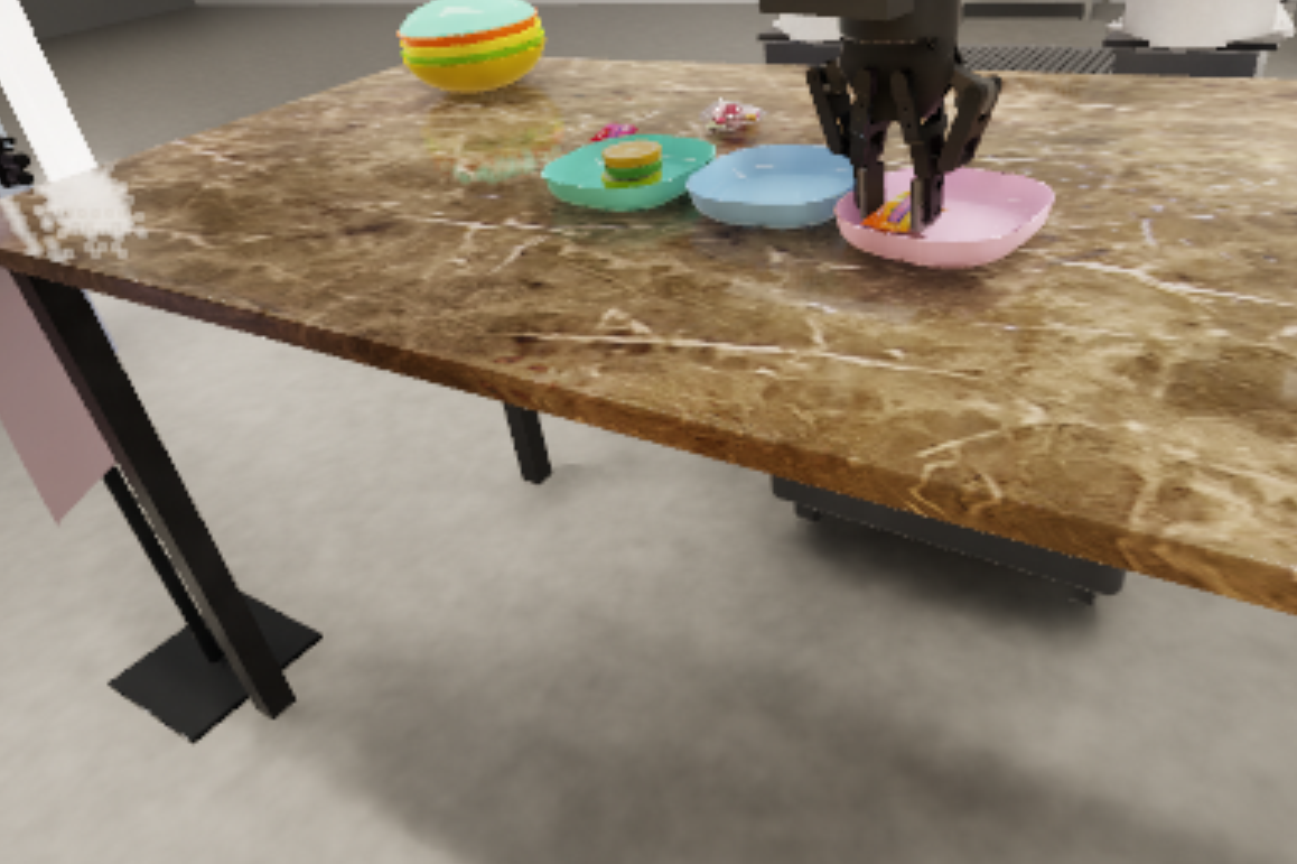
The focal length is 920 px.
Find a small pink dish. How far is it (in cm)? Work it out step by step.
Location: (969, 200)
Edge pixels: (854, 242), (1054, 198)
Size in the image = sqrt((1054 - 854)**2 + (242 - 198)**2) = 205 px
True size ~ 14.4 cm
Depth = focal length * true size / size in the image = 920 * 14.4 / 205 = 64.6 cm
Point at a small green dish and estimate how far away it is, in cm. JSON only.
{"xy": [582, 176], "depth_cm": 80.6}
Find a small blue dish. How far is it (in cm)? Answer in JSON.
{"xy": [750, 189], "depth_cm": 73.8}
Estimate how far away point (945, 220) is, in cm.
64.6
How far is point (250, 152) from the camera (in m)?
1.006
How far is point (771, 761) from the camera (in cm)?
115.3
